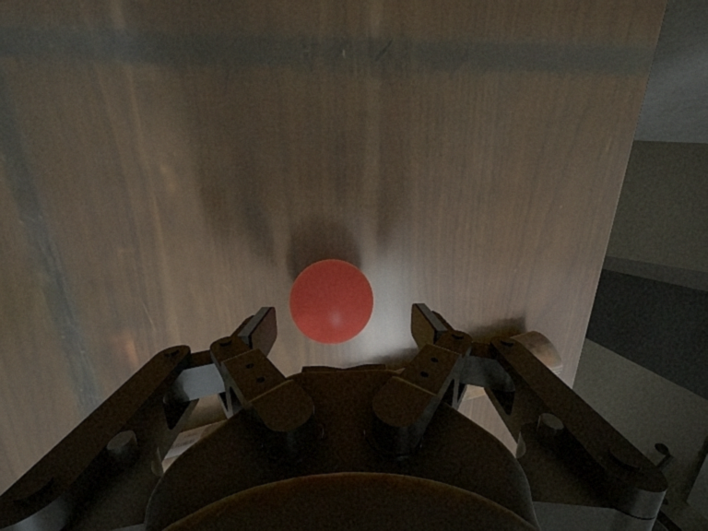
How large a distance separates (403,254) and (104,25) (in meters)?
0.263

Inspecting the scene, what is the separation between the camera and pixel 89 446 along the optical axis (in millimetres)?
56

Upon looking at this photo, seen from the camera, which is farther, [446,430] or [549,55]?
[549,55]

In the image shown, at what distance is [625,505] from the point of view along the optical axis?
48 mm

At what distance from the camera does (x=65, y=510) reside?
0.047 meters

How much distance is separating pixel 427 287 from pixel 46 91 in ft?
1.042

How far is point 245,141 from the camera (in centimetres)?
17.7

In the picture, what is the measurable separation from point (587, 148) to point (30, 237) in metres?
0.453

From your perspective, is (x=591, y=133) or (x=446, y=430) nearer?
(x=446, y=430)

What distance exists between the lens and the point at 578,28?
0.569ft

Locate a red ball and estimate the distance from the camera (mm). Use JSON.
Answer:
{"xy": [324, 287], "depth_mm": 148}

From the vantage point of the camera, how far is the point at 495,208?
0.200m

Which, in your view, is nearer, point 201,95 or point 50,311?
point 201,95

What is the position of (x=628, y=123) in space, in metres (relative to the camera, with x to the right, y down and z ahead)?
(0.224, -0.116, 0.191)

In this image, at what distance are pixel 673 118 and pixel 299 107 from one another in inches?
54.02

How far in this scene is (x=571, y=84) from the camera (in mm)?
182

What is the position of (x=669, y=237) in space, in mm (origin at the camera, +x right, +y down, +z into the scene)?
(1577, -140, 1167)

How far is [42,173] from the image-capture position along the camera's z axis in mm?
173
